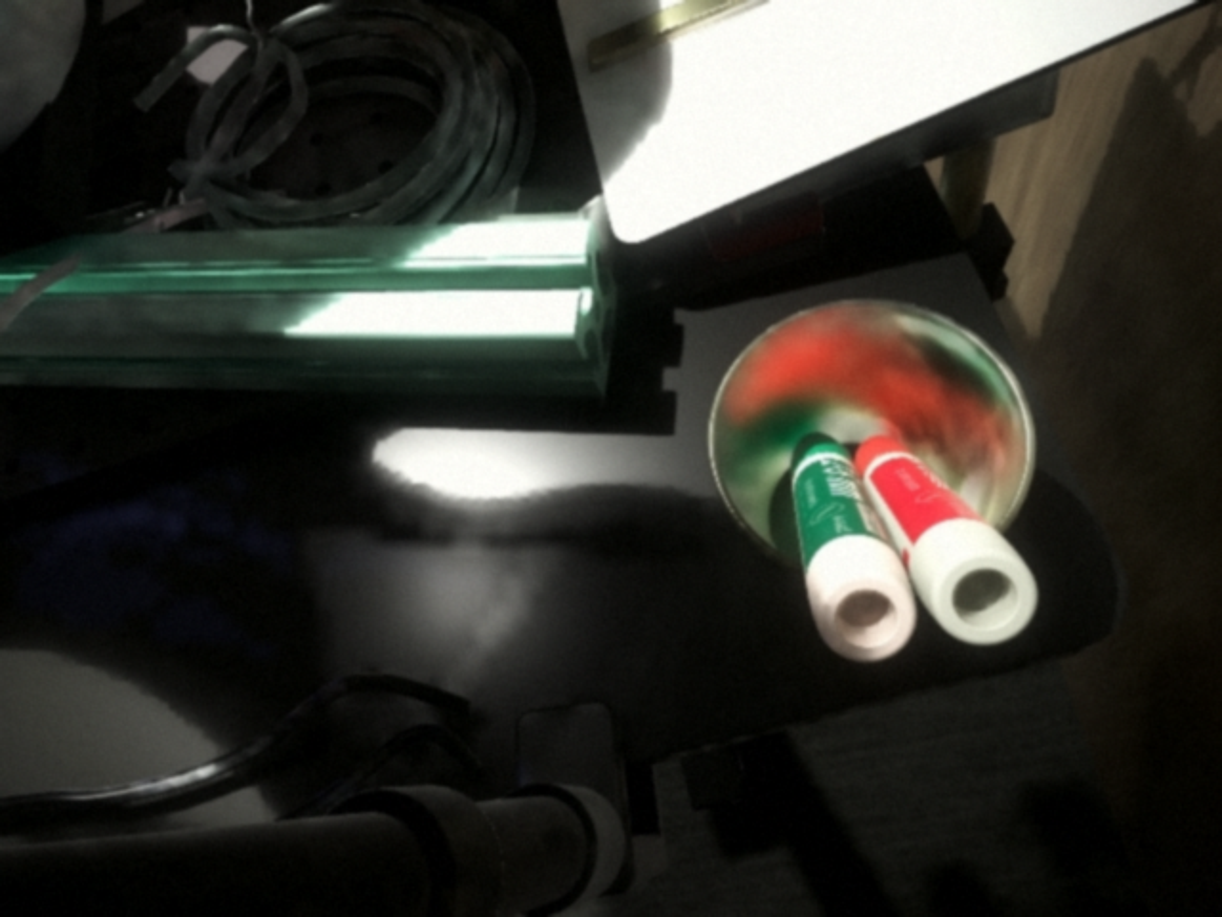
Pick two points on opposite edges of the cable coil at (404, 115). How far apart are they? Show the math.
Actual size: about 13.2 cm
Edges: (190, 115), (534, 115)
Size in the image = 534 - 190 = 344 px
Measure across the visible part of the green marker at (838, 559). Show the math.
Actual size: about 1.6 cm
Edges: (803, 572), (891, 542)
Size in the image = sqrt((891 - 803)^2 + (572 - 542)^2) = 93 px
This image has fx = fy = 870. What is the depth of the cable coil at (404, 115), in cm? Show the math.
Depth = focal length * actual size / size in the image = 870 * 13.2 / 344 = 33.4 cm
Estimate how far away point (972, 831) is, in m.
1.073
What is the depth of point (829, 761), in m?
1.136
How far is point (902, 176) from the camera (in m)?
0.291
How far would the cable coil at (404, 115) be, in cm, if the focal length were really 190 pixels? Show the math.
Depth = focal length * actual size / size in the image = 190 * 13.2 / 344 = 7.3 cm
